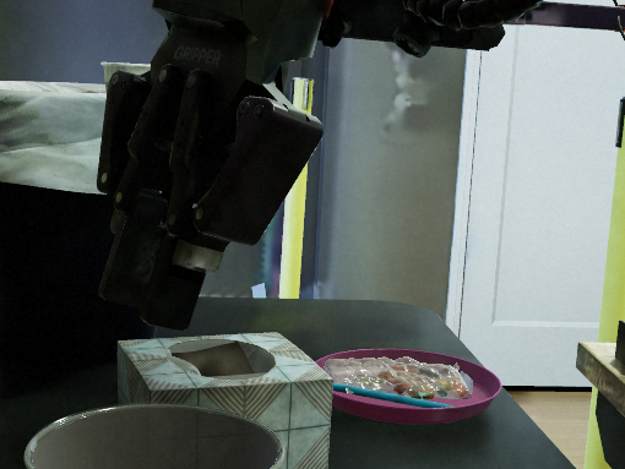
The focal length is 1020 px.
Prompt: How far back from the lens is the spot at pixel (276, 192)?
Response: Approx. 40.4cm

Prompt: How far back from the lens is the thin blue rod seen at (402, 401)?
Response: Approx. 94.1cm

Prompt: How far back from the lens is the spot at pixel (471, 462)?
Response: Approx. 84.1cm

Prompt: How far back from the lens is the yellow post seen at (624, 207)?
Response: Approx. 182.2cm

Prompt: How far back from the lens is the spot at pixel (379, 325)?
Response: Approx. 126.7cm

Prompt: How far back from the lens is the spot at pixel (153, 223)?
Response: Approx. 46.2cm

